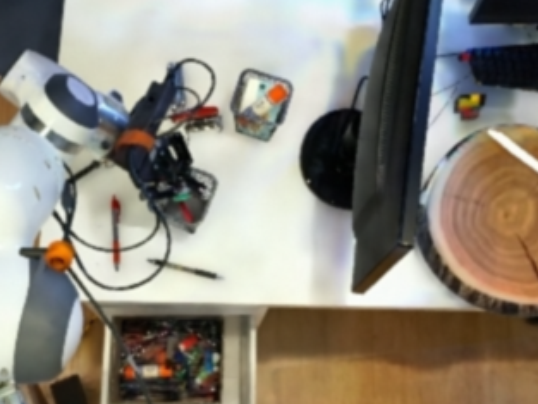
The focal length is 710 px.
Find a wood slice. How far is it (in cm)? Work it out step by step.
Position in the image: (521, 207)
Edge pixels: (513, 123), (513, 315)
Size in the image = 315 − 123 = 192 px
Physical size ≈ 36.9 cm
Distance = focal length × physical size ÷ size in the image = 710 × 36.9 ÷ 192 = 136.5 cm
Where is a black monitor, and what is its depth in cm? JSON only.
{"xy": [384, 219], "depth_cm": 95.0}
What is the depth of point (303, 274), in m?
1.294
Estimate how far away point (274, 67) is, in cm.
140.2
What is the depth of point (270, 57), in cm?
140.8
